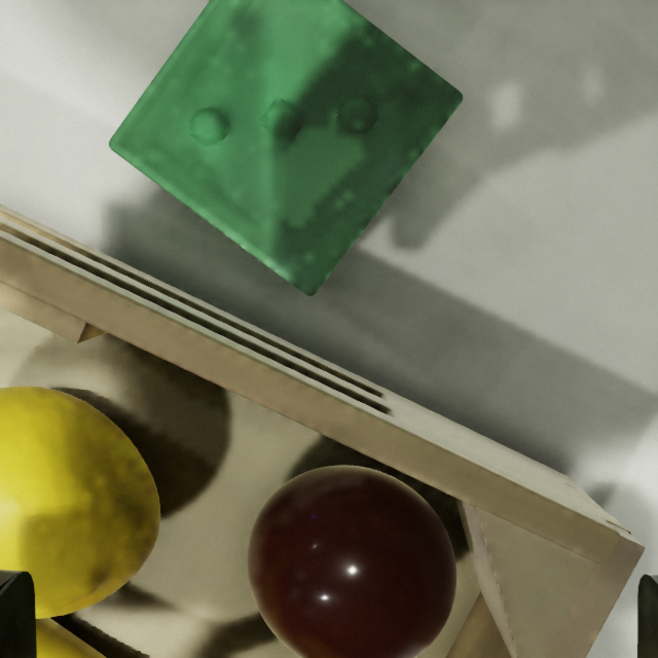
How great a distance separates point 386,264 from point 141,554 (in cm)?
10.1

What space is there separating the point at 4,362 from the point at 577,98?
0.585 ft

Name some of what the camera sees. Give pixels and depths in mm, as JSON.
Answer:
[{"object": "green cube", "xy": [267, 120], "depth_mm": 151}, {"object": "dark plum", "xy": [316, 571], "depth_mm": 168}]

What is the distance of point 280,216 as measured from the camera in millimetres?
154

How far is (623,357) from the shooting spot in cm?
21.1

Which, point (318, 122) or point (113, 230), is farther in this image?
point (113, 230)

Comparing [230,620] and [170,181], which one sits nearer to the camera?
[170,181]

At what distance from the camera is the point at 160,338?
0.155 m

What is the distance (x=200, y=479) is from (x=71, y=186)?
9.1cm

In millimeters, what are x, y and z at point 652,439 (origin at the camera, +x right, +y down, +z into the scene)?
(96, 33, 213)

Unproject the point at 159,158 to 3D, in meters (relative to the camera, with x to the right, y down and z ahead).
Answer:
(-0.036, -0.036, 0.152)

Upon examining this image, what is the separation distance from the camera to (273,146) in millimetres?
153

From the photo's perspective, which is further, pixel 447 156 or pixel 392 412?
pixel 447 156

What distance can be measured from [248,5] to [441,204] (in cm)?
8.0

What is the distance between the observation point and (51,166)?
204mm

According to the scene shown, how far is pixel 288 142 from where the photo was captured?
0.153m

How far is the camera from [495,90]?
203mm

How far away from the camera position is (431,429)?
0.177 metres
